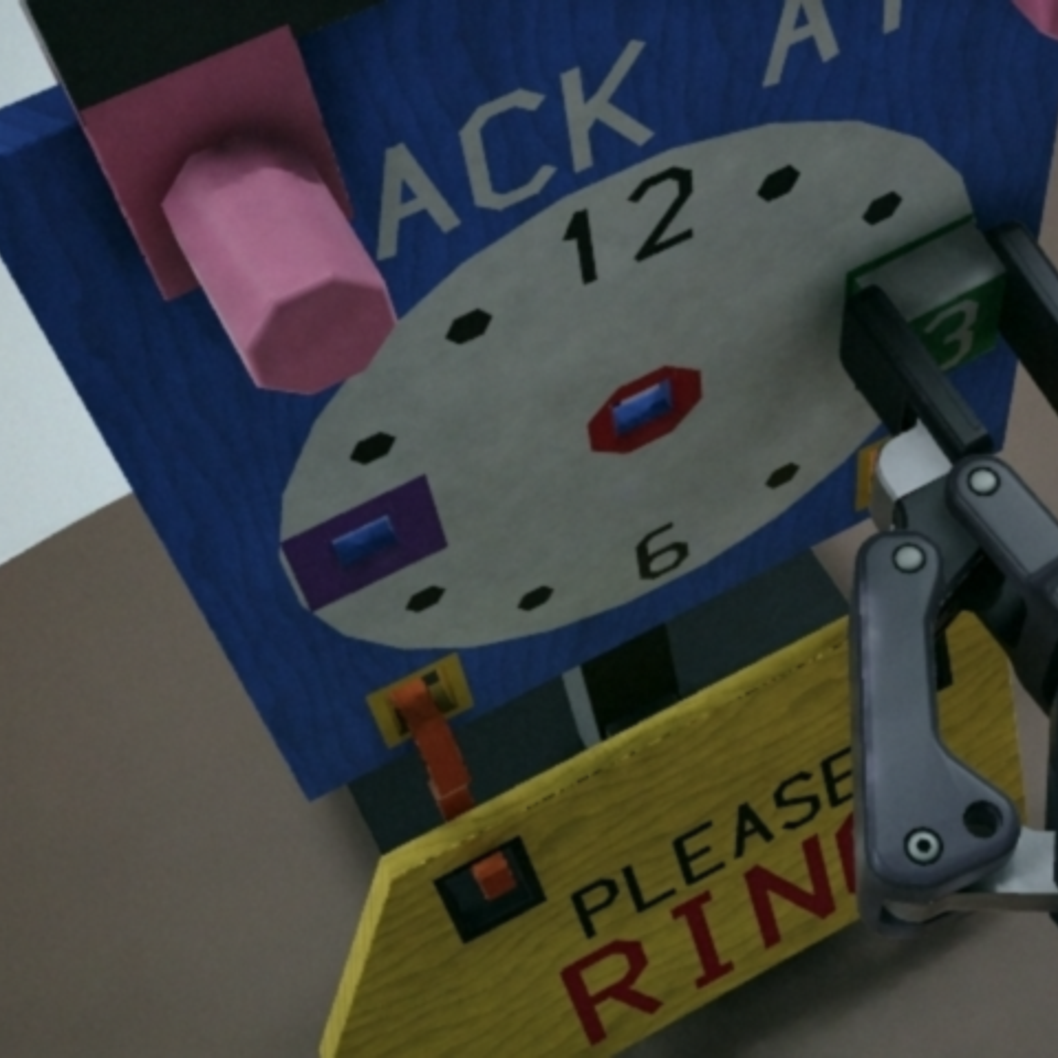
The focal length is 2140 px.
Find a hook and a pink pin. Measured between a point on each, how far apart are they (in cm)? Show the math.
Hook: at (415, 695), depth ≈ 42.2 cm
Pink pin: at (276, 254), depth ≈ 24.2 cm
Offset in the image plane ≈ 6.6 cm
Depth offset = 42.2 − 24.2 = 18.0 cm
Total distance = √(offset in the image plane² + depth offset²) = √(6.6² + 18.0²) = 19.2 cm
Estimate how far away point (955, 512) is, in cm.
34.3
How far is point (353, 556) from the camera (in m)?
0.365
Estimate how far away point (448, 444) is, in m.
0.348
